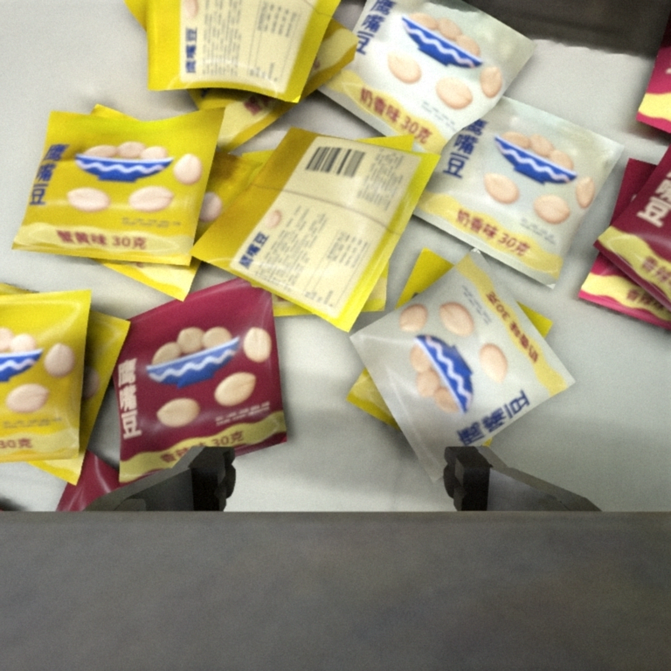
The spot at (667, 299) is at a depth of 19 centimeters.
The distance between the lens and the spot at (242, 247) is 18 centimeters.
In the comparison between the white packet at (455, 339) and the spot at (29, 254), the closer to the camera is the white packet at (455, 339).
